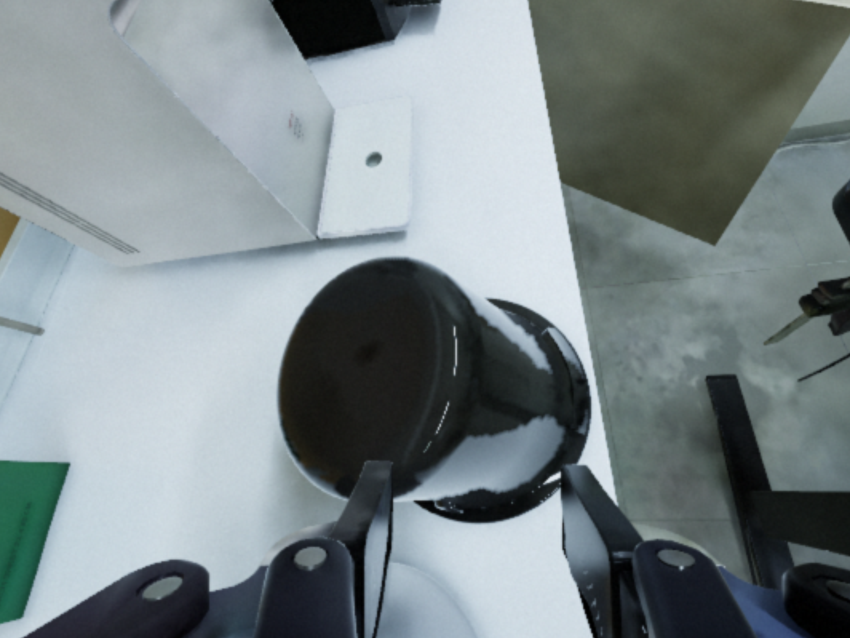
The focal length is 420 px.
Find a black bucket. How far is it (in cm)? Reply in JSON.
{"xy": [373, 366], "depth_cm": 21.1}
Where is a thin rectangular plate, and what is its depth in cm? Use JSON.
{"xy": [376, 229], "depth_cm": 40.8}
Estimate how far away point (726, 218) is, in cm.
97.3
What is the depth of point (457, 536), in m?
0.299
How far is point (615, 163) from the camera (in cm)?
105.2
